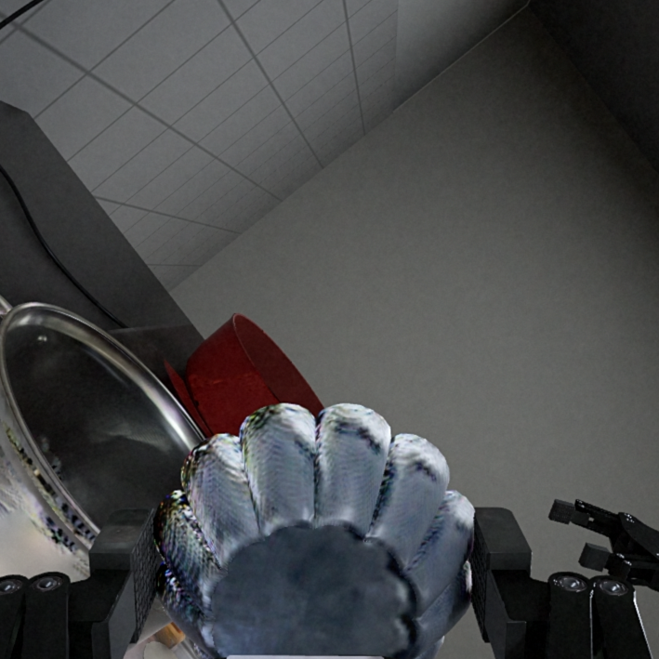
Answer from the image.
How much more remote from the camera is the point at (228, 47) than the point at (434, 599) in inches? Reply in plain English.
From the camera, the point at (228, 47) is more distant than the point at (434, 599) by 56.0 inches.
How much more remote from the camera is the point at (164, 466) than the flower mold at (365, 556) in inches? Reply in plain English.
From the camera, the point at (164, 466) is more distant than the flower mold at (365, 556) by 15.7 inches.
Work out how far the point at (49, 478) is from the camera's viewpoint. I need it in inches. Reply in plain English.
The point at (49, 478) has a depth from the camera of 13.6 inches.
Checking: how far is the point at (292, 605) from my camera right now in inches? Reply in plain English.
The camera's distance to the point at (292, 605) comes out to 5.3 inches.
